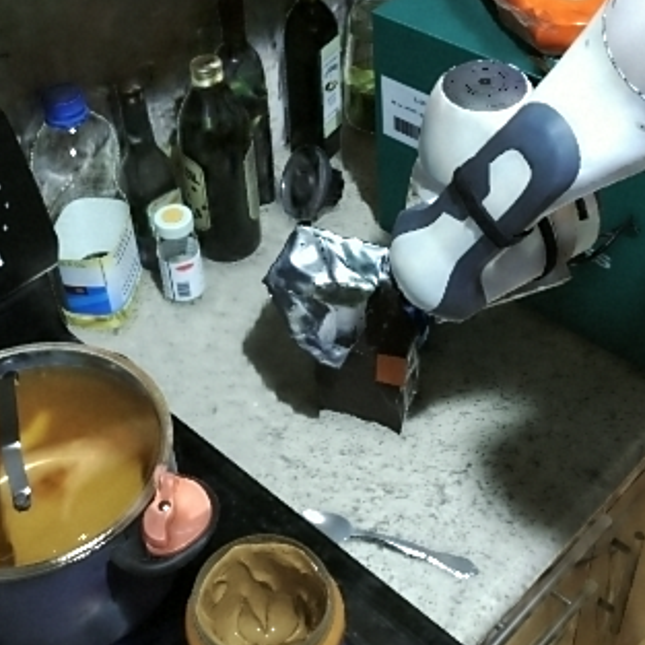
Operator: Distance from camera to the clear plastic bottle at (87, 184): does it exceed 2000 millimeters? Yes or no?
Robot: No.
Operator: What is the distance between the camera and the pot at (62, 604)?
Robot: Approximately 778 millimeters.
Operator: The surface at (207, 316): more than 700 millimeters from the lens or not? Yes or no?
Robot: Yes.
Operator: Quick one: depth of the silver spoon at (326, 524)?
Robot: Approximately 988 millimeters.
